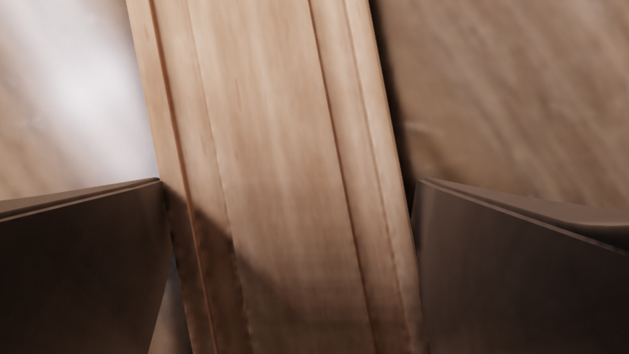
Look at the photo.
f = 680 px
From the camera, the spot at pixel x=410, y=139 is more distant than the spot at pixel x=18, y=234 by 6 cm.
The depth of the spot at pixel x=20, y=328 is 6 cm.
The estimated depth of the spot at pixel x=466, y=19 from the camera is 12 cm.
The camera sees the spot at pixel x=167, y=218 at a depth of 11 cm.
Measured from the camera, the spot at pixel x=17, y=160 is 12 cm away.
